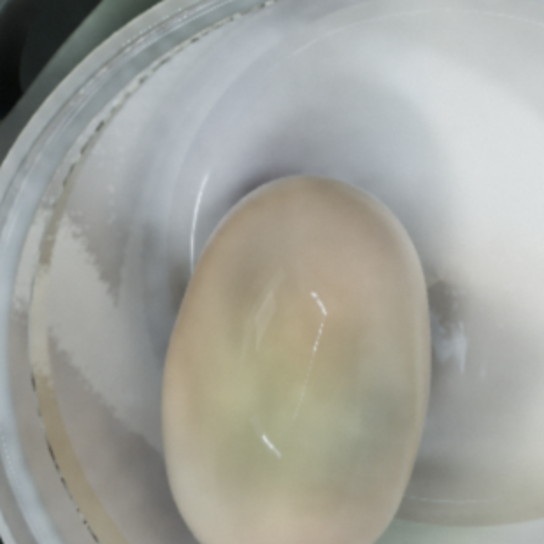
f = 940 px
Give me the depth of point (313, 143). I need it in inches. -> Approx. 6.1 inches.
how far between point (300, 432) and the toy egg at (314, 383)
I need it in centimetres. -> Approx. 0.7 centimetres.
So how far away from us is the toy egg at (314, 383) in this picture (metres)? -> Approx. 0.127 metres.
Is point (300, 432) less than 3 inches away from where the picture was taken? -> No.
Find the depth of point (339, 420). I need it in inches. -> Approx. 5.1 inches.
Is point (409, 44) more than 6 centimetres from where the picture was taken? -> Yes.
